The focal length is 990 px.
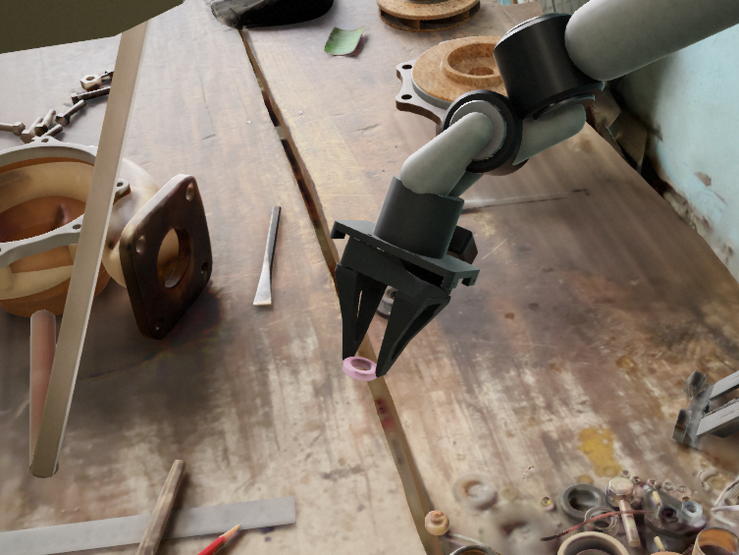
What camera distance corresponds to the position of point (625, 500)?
70.7 centimetres

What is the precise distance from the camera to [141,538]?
71.7 centimetres

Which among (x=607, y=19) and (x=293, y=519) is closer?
(x=607, y=19)

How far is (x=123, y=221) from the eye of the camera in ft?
2.818

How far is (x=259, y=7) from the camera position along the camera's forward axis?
4.405 ft

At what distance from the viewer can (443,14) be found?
50.88 inches

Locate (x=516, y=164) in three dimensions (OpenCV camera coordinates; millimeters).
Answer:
(106, -81, 710)

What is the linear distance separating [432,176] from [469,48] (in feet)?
1.440

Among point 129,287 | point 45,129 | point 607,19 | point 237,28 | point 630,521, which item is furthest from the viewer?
point 237,28

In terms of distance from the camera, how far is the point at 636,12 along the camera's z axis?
62.0 cm

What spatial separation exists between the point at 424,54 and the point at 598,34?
0.477 metres

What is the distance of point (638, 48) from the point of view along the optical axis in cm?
63.2

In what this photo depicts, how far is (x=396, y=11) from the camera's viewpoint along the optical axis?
4.292 ft

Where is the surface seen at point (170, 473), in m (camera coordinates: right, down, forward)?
(-0.151, 0.148, 0.749)

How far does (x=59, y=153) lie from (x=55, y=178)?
0.081 feet

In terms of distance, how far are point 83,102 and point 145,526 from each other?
2.157 feet

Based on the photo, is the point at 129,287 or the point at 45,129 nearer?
the point at 129,287
